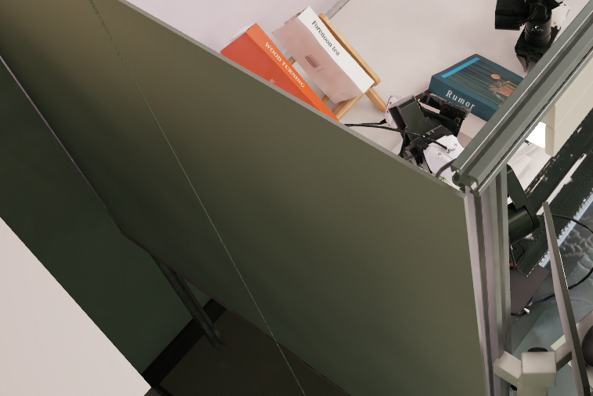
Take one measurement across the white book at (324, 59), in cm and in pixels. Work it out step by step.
Physical span ≈ 22.3 cm
Edges: (289, 18), (355, 96)
Apparent span = √((355 - 289)² + (96 - 18)²) = 102 px
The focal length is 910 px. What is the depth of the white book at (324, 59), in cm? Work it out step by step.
Depth = focal length × physical span / apparent span = 910 × 22.3 / 102 = 199.0 cm
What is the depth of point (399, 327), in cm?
125.8
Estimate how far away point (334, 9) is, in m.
2.374
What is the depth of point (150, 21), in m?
1.034
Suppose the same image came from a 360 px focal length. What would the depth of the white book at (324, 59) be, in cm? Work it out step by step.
Depth = focal length × physical span / apparent span = 360 × 22.3 / 102 = 78.7 cm
